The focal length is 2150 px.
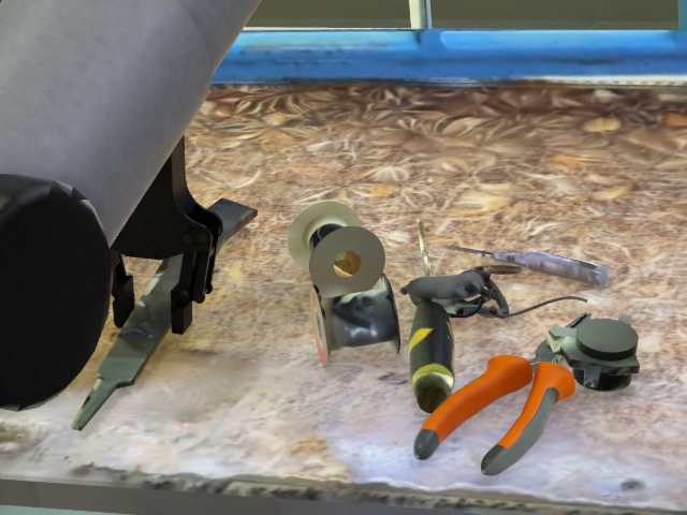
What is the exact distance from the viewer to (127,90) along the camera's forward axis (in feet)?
2.673

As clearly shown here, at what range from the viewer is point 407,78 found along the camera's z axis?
5.713 feet

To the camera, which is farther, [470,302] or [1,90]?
[470,302]

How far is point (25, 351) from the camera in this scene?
2.477 ft

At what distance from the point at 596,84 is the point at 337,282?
1.295ft

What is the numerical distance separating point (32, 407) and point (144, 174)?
108 mm

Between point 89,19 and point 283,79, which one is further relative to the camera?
point 283,79

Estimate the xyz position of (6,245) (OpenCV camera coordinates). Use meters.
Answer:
(-0.116, -0.004, 0.738)

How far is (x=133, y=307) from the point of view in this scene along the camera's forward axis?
138.9 centimetres

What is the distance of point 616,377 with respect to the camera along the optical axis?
4.147 feet

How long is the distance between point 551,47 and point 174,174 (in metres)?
0.469

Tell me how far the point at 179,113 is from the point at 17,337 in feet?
0.447

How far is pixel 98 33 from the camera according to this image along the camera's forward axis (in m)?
0.818

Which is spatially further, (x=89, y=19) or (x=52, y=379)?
(x=89, y=19)

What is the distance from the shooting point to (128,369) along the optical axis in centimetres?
132.7

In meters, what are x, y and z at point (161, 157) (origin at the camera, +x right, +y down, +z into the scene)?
(-0.071, -0.039, 0.840)

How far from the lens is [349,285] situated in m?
1.405

